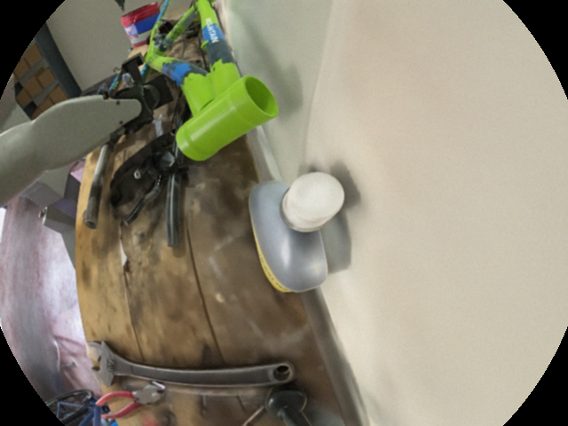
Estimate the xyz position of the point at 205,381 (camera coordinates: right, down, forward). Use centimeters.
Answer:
(-11.3, 24.1, 22.0)

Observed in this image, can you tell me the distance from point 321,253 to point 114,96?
36.1 cm

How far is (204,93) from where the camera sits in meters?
0.208

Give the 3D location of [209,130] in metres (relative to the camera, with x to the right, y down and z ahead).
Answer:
(-0.076, -0.085, 0.195)

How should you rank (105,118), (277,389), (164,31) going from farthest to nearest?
(164,31) > (277,389) > (105,118)

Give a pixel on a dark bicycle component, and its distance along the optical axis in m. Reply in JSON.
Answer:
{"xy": [161, 167], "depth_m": 0.309}

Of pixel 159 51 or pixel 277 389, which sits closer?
pixel 277 389

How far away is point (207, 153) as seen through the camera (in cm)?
22.6

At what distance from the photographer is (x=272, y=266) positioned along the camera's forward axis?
0.619 feet

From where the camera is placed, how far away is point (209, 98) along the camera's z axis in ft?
0.667

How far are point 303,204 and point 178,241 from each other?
238 millimetres

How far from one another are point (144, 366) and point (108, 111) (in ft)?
1.237

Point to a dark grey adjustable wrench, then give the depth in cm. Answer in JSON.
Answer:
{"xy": [251, 374], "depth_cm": 23.2}

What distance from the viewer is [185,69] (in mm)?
249

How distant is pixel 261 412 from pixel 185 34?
1274 mm

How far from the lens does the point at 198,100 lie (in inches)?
8.24

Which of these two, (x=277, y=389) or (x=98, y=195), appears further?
(x=98, y=195)

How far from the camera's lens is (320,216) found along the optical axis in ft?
0.454

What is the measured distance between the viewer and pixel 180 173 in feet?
1.105
